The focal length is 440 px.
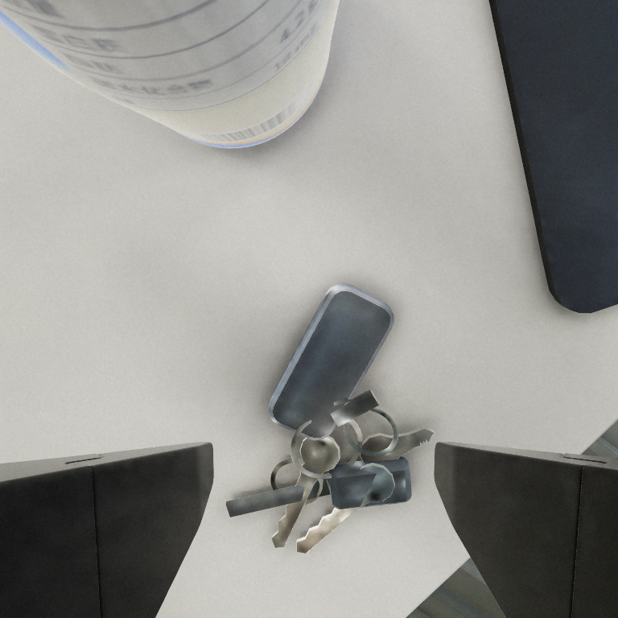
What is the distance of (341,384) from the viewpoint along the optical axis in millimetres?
183

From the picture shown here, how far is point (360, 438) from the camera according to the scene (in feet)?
0.64

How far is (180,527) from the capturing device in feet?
0.29

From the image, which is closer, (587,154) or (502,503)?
(502,503)

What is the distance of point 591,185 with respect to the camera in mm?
169

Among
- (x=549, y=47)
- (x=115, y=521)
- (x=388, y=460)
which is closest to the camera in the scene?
(x=115, y=521)

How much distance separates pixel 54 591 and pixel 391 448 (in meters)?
0.15

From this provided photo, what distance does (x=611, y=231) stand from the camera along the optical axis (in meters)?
0.17

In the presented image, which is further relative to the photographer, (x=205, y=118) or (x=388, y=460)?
(x=388, y=460)

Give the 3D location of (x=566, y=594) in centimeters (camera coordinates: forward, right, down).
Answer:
(6.2, 3.6, 4.0)

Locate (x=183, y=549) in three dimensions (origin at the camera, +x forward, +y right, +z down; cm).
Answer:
(8.8, -2.5, 4.8)

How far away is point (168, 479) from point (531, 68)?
0.575ft

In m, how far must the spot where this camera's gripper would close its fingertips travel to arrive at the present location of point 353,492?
0.10

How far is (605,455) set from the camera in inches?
35.76

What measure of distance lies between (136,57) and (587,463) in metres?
0.09

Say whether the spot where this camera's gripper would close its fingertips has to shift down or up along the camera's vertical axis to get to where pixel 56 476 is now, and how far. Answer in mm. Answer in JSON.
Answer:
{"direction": "up", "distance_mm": 18}

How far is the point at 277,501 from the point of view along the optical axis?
0.654 feet

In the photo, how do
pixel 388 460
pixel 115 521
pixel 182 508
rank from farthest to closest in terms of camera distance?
pixel 388 460 → pixel 182 508 → pixel 115 521

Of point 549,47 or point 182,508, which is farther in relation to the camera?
point 549,47

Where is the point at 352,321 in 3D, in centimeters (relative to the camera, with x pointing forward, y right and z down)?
(17.7, 1.7, 0.5)

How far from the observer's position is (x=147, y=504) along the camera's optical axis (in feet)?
0.24

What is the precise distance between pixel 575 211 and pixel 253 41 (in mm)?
152

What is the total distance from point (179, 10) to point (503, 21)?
145 millimetres

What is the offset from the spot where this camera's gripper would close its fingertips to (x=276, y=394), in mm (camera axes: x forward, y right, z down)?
(72, -17, -2)

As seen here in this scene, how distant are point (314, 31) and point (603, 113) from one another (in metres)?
0.14

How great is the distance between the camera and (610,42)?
0.514 ft

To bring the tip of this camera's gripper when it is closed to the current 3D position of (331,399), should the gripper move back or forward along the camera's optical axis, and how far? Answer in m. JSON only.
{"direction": "forward", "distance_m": 0.073}
